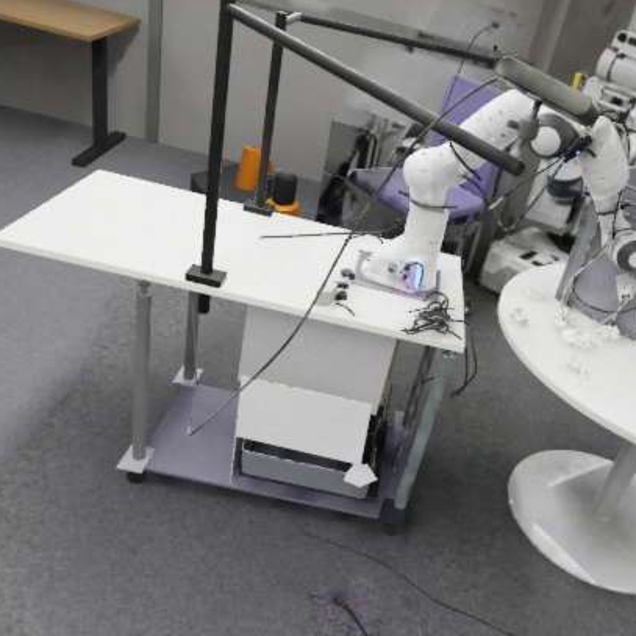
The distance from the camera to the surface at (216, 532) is 2.08 m.
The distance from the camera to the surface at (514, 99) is 1.62 m.
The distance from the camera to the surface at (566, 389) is 1.70 m.
